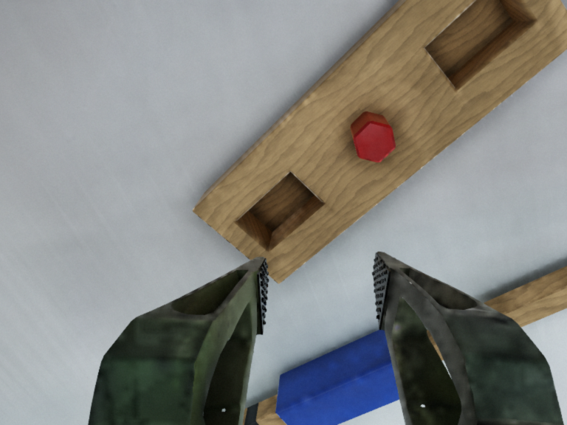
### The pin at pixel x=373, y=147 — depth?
Roughly 6.8 in.

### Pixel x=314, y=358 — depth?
Roughly 11.4 in.

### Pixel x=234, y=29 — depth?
Roughly 8.0 in.

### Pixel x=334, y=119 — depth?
Roughly 7.5 in.

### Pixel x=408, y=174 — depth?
Roughly 7.8 in.

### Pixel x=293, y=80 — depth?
Roughly 8.3 in.

